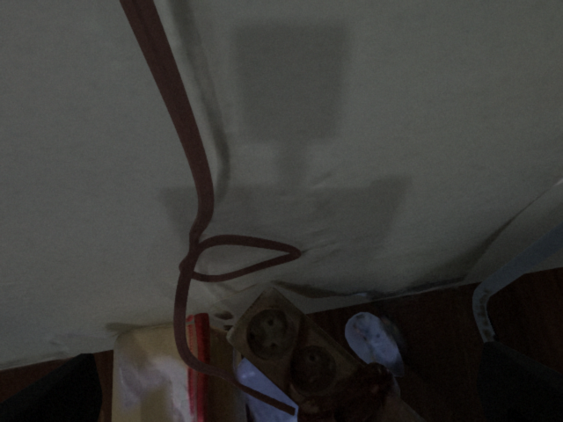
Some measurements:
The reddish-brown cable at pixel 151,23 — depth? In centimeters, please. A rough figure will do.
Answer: Depth: 11 centimeters.
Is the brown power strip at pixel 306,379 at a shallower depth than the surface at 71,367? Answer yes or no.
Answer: no
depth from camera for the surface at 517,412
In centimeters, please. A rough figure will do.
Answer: Maybe 10 centimeters.
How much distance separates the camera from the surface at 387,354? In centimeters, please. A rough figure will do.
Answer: Close to 49 centimeters.
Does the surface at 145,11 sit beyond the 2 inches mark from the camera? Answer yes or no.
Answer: yes
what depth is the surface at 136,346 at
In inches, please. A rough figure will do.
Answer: Maybe 21 inches.
